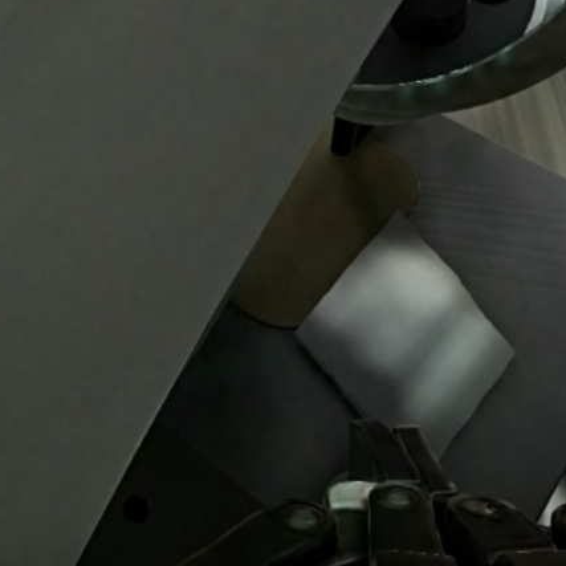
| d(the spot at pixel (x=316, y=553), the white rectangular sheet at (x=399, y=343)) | 8.9 cm |
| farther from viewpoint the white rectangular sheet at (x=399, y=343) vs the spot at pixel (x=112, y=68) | the white rectangular sheet at (x=399, y=343) |
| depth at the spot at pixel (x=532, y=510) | 17.1 cm |
